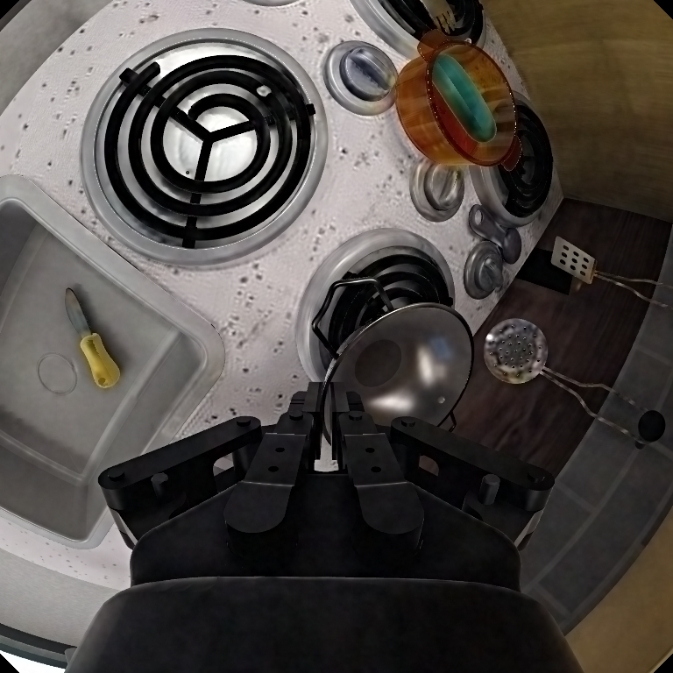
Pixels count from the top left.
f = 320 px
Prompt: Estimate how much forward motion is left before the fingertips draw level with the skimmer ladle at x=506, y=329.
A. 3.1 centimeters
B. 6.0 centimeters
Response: B. 6.0 centimeters

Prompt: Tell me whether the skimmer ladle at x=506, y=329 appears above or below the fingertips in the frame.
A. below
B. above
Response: B. above

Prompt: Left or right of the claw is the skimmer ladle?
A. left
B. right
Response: B. right

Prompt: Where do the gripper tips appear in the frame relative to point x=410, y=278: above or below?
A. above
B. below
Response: B. below

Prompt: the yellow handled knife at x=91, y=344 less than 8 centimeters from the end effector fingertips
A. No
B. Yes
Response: A. No

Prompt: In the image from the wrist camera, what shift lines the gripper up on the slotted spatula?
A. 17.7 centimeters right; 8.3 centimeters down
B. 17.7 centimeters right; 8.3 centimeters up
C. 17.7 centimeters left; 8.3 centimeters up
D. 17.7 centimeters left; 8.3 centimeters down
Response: B. 17.7 centimeters right; 8.3 centimeters up

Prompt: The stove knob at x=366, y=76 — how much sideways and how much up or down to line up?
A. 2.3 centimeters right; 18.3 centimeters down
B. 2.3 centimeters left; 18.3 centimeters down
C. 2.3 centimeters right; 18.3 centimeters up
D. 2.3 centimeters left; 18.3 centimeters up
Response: C. 2.3 centimeters right; 18.3 centimeters up

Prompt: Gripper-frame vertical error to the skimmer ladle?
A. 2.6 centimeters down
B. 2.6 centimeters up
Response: B. 2.6 centimeters up

